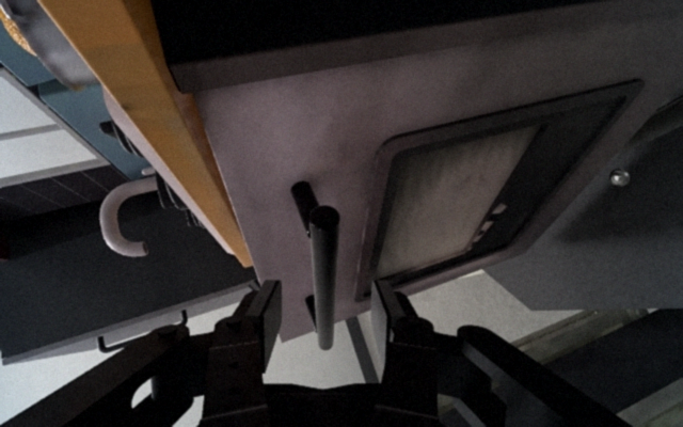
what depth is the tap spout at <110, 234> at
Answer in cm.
57.3 centimeters

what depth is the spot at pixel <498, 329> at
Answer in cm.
92.0 centimeters

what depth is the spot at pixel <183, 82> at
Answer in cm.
11.8 centimeters

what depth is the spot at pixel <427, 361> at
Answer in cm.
8.2 centimeters

